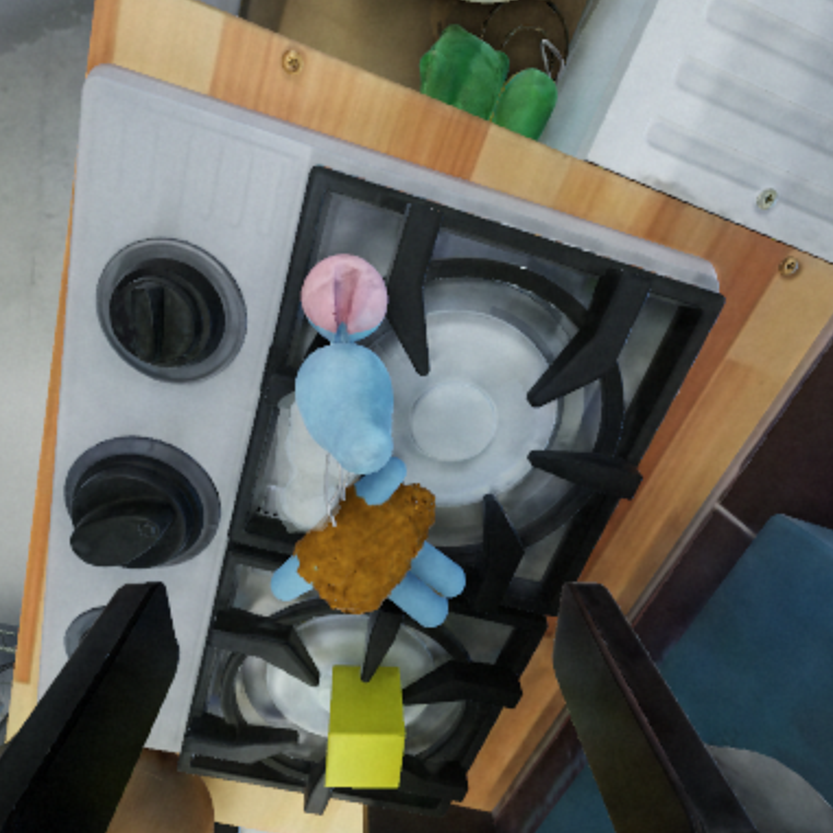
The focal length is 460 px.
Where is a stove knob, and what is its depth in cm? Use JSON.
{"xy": [134, 510], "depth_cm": 16.0}
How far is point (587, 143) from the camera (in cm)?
16.1
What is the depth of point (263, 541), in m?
0.17
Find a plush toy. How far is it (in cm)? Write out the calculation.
Location: (355, 558)
Edges: (367, 611), (378, 273)
Apparent size = √((378 - 367)² + (611 - 273)²) = 338 px
True size ≈ 10.1 cm
Distance from the camera = focal length · true size / apparent size = 460 · 10.1 / 338 = 13.7 cm
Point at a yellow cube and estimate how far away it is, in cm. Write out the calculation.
Location: (353, 731)
Edges: (327, 725), (404, 725)
Apparent size = 404 - 327 = 77 px
True size ≈ 2.9 cm
Distance from the camera = focal length · true size / apparent size = 460 · 2.9 / 77 = 17.3 cm
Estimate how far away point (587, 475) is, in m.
0.15
